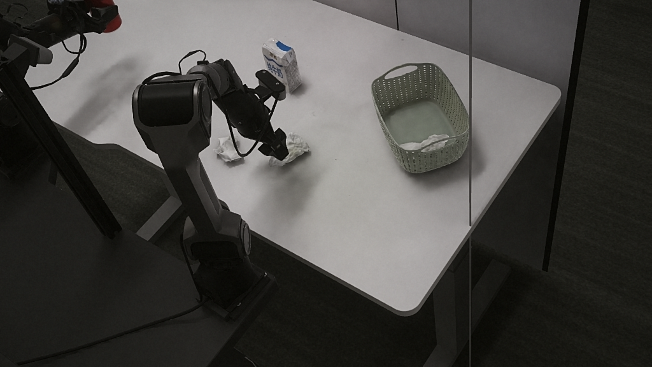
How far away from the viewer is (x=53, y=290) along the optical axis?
1.395m

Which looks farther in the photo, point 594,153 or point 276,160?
point 594,153

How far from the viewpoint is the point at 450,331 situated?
1898 mm

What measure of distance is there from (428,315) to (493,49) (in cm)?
82.9

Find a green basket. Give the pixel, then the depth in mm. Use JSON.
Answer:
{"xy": [420, 116], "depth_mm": 1536}

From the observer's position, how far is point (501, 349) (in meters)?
2.006

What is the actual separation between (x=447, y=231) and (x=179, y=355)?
51.8cm

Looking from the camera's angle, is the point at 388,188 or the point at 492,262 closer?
the point at 388,188

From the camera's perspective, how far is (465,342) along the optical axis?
2.023 meters

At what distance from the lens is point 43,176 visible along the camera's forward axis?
1572 millimetres

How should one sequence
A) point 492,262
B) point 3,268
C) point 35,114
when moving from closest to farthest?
point 35,114 < point 3,268 < point 492,262

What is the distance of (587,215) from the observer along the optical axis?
7.262ft

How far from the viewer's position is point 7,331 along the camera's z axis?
1.357 meters

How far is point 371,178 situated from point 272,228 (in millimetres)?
216

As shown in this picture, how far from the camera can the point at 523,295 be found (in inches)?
82.30

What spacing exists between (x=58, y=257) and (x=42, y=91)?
50.4 centimetres

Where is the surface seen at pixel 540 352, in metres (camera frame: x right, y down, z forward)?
(0.562, 0.443, 1.985)

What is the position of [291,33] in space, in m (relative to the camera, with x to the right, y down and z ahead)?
(-0.081, -0.348, 1.756)
